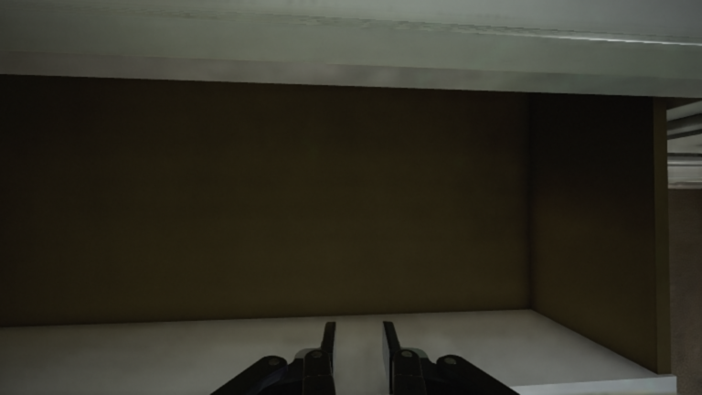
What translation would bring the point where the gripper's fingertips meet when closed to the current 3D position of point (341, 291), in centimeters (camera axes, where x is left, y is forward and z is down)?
(1.5, 11.9, 0.9)

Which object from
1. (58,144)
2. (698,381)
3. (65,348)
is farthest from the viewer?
(698,381)

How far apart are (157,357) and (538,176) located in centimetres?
37.3

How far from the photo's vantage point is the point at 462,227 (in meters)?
0.315

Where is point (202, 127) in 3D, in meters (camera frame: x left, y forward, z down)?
(0.145, 0.294, -0.068)

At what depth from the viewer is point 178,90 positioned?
29.2cm

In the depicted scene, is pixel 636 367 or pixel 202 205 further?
pixel 202 205

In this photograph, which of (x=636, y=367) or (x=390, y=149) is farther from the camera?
(x=390, y=149)

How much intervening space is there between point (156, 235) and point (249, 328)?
0.412ft

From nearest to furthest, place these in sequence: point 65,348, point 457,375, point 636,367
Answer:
point 457,375 → point 636,367 → point 65,348

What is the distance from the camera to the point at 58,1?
68mm

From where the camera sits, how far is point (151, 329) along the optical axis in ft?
0.887

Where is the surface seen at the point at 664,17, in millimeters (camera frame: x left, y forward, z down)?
(-84, 81, -48)

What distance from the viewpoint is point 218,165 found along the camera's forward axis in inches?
11.59

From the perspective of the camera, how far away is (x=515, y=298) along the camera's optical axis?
12.57 inches

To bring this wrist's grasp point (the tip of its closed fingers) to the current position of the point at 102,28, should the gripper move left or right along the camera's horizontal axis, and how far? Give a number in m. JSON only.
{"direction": "left", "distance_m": 0.067}

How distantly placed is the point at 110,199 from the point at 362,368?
0.897ft

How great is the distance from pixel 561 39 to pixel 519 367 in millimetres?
213

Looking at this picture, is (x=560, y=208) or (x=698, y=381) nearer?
(x=560, y=208)

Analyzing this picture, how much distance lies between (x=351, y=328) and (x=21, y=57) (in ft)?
0.889

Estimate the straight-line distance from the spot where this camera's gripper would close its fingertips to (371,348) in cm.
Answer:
6.2

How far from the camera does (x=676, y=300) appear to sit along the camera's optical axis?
3.390 ft

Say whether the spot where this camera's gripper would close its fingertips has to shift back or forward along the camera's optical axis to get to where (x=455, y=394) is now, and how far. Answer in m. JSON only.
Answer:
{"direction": "back", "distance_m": 0.057}

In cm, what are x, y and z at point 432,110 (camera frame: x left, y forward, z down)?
(-8.5, 31.5, -9.1)

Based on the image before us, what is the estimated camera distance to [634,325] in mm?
214

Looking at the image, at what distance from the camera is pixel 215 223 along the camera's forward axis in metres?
0.293

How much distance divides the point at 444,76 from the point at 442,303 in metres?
0.237
